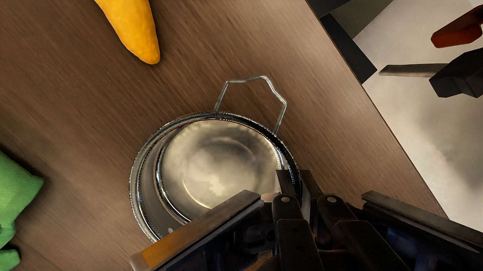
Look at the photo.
In the wrist camera image, pointing straight at the carrot plushie requires the gripper to move up.
Measured along the approach axis, the fingertips are short of the carrot plushie by 0.6 in.
